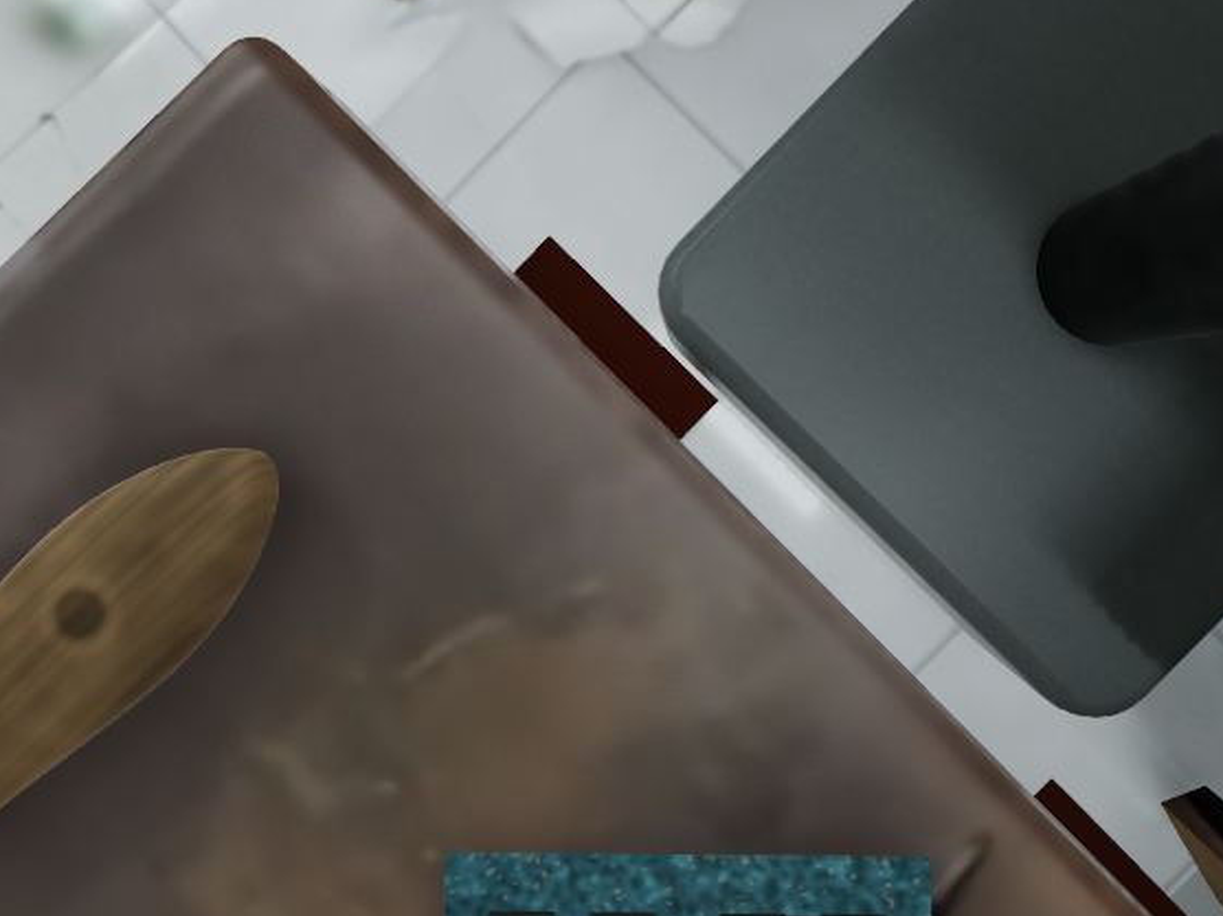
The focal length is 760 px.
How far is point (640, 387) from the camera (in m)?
0.129
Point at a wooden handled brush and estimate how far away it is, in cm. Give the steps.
Position in the image: (161, 561)
Opposite edges: (41, 539), (161, 683)
Size in pixels = sqrt((161 - 41)^2 + (683 - 539)^2) = 187 px
Actual size: about 2.4 cm
Distance = focal length * actual size / size in pixels = 760 * 2.4 / 187 = 9.8 cm
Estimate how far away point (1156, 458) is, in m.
0.648
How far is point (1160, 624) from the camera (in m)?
0.650
